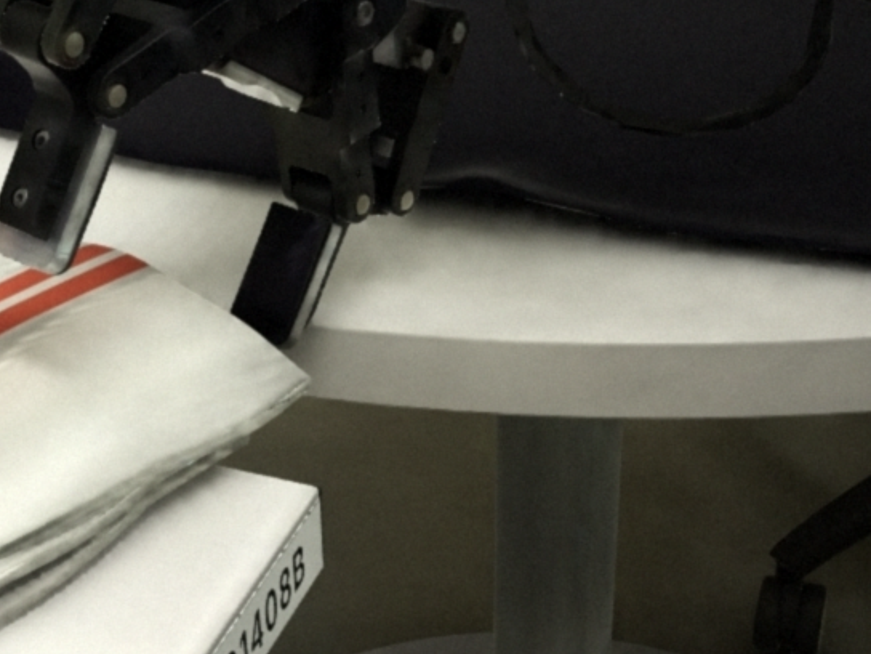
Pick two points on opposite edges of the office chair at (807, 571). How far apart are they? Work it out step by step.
Actual size ≈ 13.5 cm
Edge pixels: (772, 652), (841, 493)
Apparent size = √((841 − 772)² + (652 − 493)²) = 173 px
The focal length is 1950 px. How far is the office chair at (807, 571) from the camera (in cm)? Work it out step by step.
Depth = focal length × actual size ÷ apparent size = 1950 × 13.5 ÷ 173 = 152.2 cm
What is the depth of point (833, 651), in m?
1.540
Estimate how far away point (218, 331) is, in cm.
50.9
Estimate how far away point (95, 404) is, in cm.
48.3
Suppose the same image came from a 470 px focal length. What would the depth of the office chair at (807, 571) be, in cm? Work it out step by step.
Depth = focal length × actual size ÷ apparent size = 470 × 13.5 ÷ 173 = 36.7 cm
